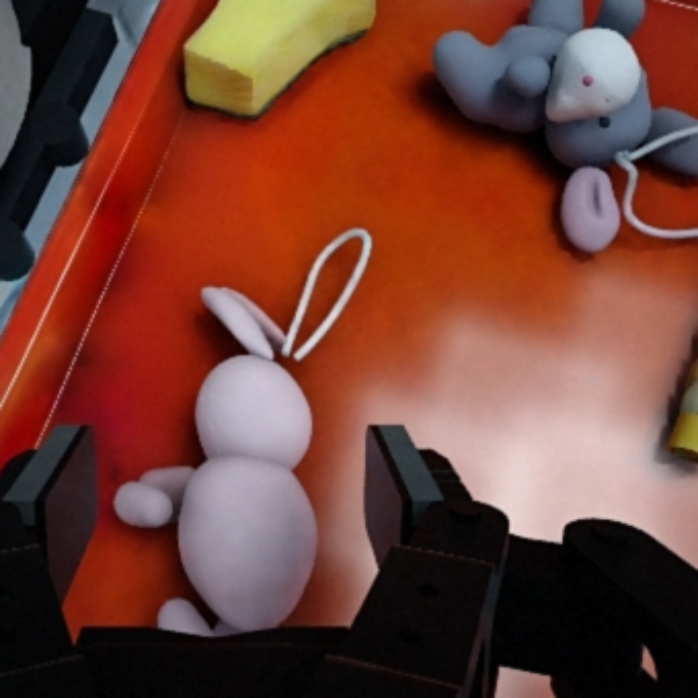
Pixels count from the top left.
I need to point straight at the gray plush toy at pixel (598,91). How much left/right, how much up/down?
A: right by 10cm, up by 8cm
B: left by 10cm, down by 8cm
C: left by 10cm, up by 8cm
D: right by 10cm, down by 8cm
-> A
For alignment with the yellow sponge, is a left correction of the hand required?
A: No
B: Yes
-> A
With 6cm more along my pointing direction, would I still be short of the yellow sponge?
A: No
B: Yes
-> B
